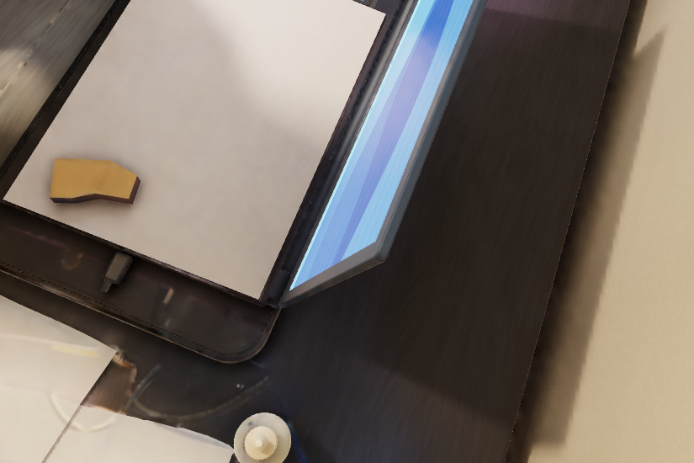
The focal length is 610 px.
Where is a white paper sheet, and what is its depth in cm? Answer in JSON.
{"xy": [219, 115], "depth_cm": 52.5}
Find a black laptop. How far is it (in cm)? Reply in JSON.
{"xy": [389, 84], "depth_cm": 49.2}
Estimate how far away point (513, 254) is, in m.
0.57
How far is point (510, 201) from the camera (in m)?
0.59
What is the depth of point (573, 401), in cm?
51.4
